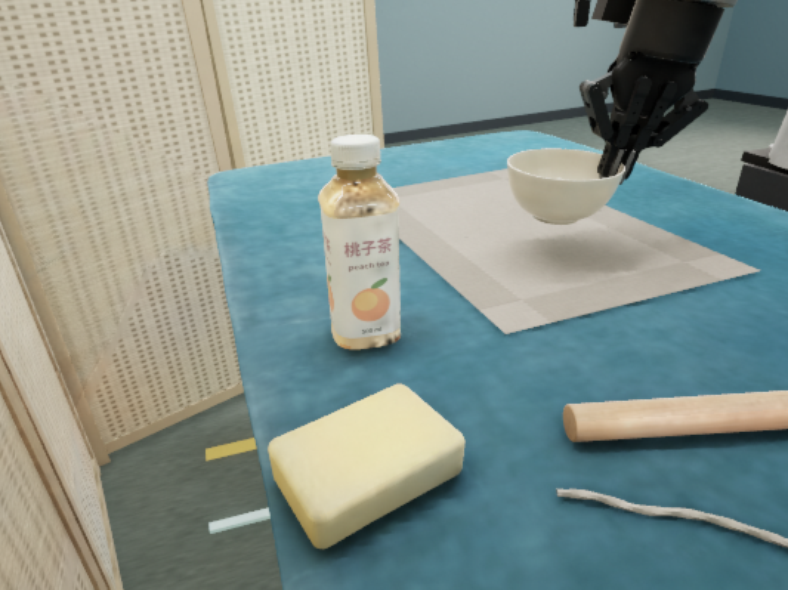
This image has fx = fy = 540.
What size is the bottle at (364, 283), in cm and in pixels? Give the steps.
True size: about 15.6 cm
Endpoints: (356, 170), (369, 347)
Apparent size = sqrt((369 - 356)^2 + (347 - 170)^2) = 177 px
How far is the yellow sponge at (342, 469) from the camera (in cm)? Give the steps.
True size: about 11.0 cm
Endpoints: (287, 501), (439, 415)
Apparent size = sqrt((439 - 287)^2 + (501 - 415)^2) = 175 px
Depth = focal length * true size / apparent size = 540 * 11.0 / 175 = 33.9 cm
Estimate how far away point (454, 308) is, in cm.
54.3
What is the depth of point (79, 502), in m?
0.929
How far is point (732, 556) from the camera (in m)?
0.293
